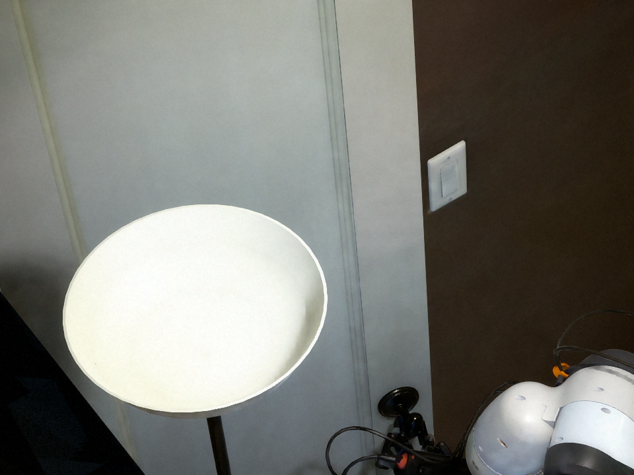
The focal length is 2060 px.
Between the floor lamp at (133, 308) and the spot at (223, 8), how far is it?
around 0.44 metres

How far does the camera sit from the floor lamp at (133, 308)?
around 2.29 metres

From the camera, how far is the spot at (456, 128)?
around 3.12 metres

Camera-to-spot at (316, 191) range?
around 2.82 metres

